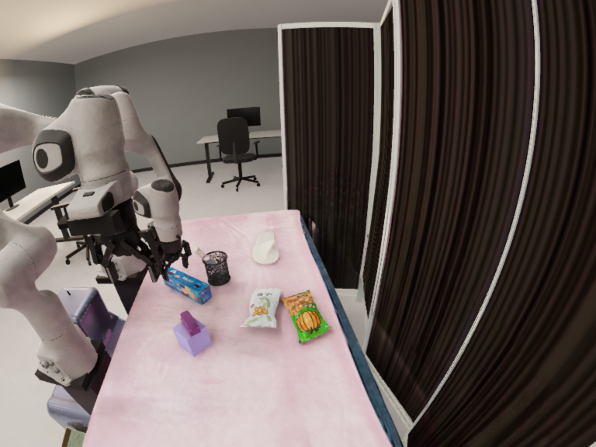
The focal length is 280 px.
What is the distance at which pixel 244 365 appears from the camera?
0.636 m

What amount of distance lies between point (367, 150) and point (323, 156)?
240mm

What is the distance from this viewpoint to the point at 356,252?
172.2 cm

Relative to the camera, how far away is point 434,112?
67.7 centimetres

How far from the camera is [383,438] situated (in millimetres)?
432

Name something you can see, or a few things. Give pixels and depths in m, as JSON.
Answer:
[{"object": "white slipper", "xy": [261, 249], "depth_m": 1.111}, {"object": "block", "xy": [195, 348], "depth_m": 0.648}, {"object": "blue box", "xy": [188, 287], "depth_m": 0.844}, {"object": "black pen holder", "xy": [217, 279], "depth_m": 0.925}, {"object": "purple toy brick", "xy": [188, 325], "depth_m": 0.622}]

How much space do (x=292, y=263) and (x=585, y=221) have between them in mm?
934

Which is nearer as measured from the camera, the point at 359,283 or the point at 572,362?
the point at 572,362

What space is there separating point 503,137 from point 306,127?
1.075m

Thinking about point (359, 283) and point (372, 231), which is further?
point (359, 283)

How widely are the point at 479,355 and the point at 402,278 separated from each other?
47.1 cm

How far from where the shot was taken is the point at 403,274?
95.9 cm

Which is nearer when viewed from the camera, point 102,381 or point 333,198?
point 102,381

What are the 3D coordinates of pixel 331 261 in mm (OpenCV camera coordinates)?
(218, 243, 1773)

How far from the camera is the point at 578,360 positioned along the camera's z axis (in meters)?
0.202

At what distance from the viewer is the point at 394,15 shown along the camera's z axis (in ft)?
2.302

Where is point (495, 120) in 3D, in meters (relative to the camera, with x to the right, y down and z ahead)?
(0.451, -0.235, 0.494)

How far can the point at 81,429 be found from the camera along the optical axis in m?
0.677
